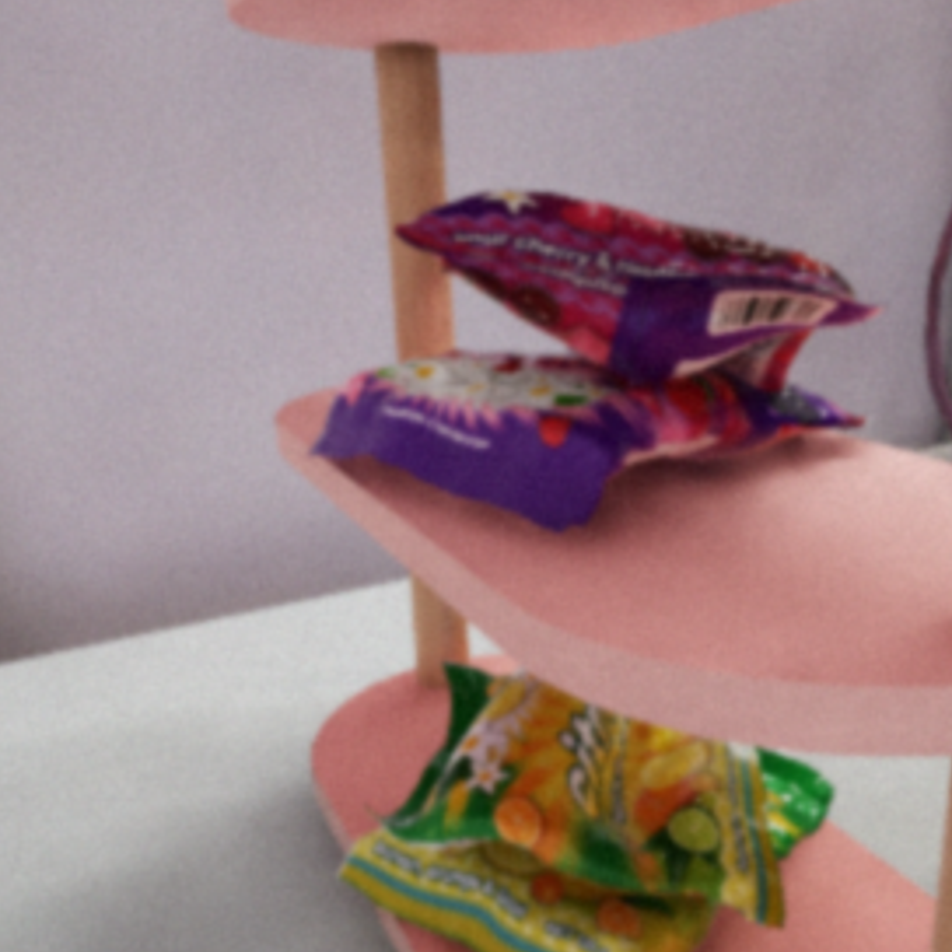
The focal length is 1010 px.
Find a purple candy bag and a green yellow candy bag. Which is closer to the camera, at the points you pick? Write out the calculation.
Purple candy bag: pixel (624, 271), depth ≈ 27.4 cm
Green yellow candy bag: pixel (691, 803), depth ≈ 35.6 cm
Comparison: 27.4 < 35.6
Closer to the camera: purple candy bag
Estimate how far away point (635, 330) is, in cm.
28.2
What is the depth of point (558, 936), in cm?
33.8
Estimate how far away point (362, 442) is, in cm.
32.6
